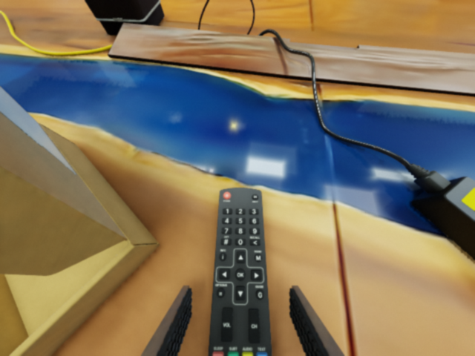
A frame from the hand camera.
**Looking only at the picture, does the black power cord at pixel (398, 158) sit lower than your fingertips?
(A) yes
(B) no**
(B) no

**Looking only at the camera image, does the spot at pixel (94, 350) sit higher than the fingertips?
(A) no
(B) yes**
(A) no

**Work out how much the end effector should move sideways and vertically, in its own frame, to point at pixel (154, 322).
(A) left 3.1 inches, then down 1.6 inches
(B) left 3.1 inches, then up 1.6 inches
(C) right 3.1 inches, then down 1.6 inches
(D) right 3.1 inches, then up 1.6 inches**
(A) left 3.1 inches, then down 1.6 inches

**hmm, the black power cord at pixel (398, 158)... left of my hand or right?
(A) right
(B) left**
(A) right

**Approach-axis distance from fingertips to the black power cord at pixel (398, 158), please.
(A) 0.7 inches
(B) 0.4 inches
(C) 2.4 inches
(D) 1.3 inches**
(C) 2.4 inches

